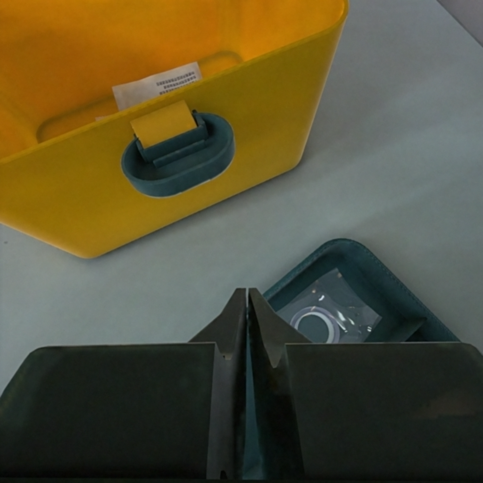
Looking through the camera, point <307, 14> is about 18 centimeters away.
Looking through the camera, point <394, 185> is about 25 centimeters away.
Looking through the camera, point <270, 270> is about 23 centimeters away.
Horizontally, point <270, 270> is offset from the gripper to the right.
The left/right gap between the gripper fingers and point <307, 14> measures 4 centimeters to the right.
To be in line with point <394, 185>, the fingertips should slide 12 centimeters to the right.
